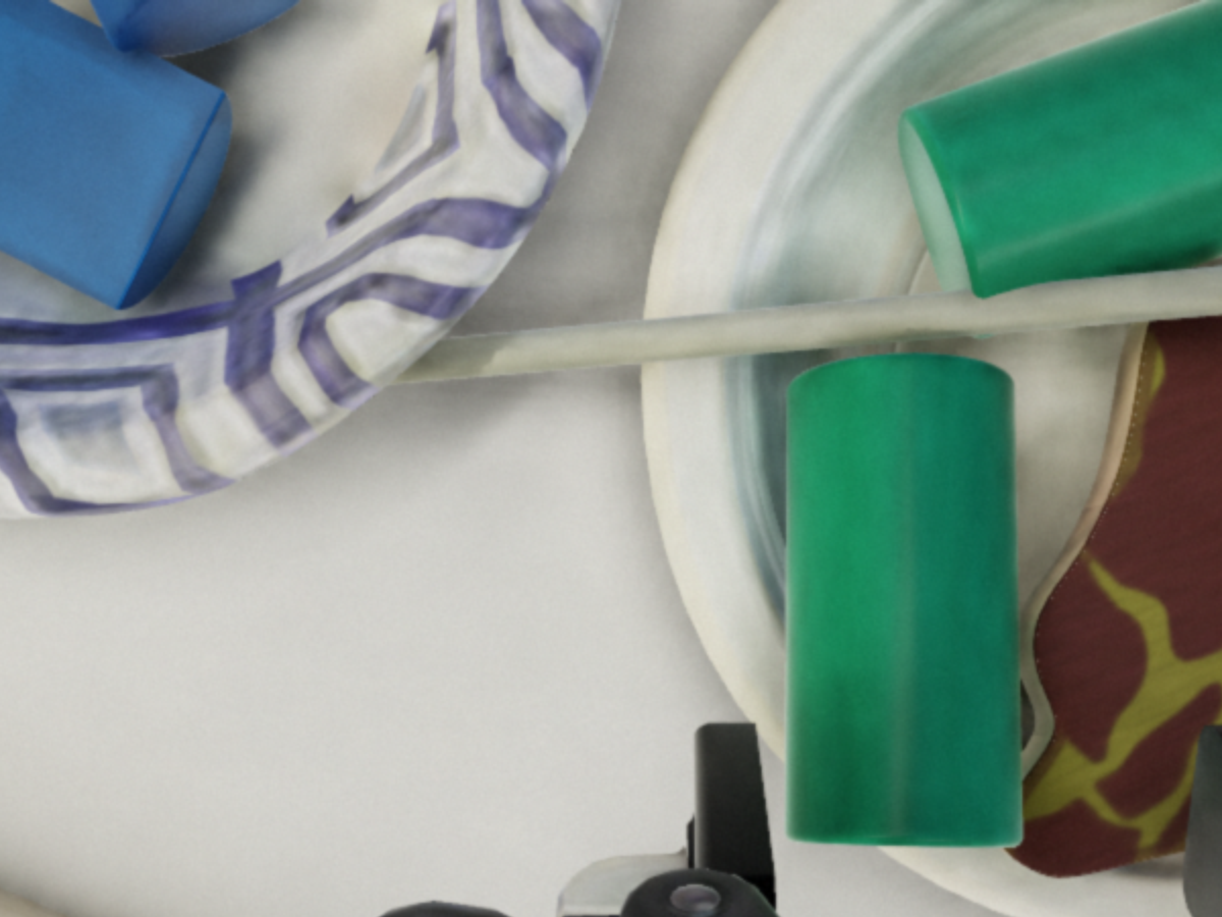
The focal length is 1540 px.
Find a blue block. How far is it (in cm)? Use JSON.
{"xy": [37, 102], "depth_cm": 19.7}
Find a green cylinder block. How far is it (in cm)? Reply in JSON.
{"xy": [864, 573], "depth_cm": 18.6}
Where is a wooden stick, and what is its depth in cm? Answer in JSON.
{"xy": [705, 339], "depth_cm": 19.5}
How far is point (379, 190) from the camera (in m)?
0.202
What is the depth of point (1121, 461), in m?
0.203
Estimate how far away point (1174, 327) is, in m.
0.202
